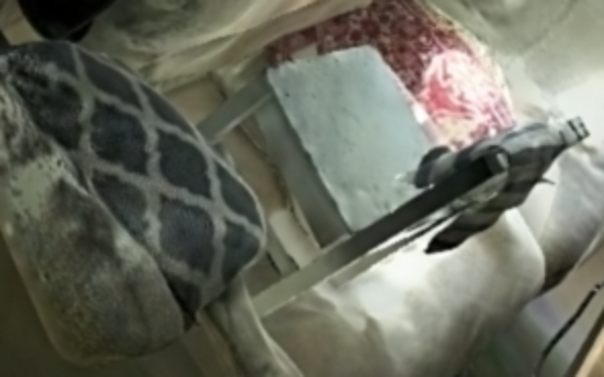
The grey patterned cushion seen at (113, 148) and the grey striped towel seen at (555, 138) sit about 0.6 metres from each other.
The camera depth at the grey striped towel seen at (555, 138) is 1.7 metres.
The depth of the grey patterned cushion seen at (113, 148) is 1.6 metres.
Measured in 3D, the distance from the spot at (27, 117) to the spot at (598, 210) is 1.5 metres.
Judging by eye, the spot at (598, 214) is 2.6 metres from the camera.
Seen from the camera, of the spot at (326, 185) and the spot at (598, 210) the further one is the spot at (598, 210).
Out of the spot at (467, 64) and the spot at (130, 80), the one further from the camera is the spot at (467, 64).
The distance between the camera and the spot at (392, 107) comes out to 1.9 metres.
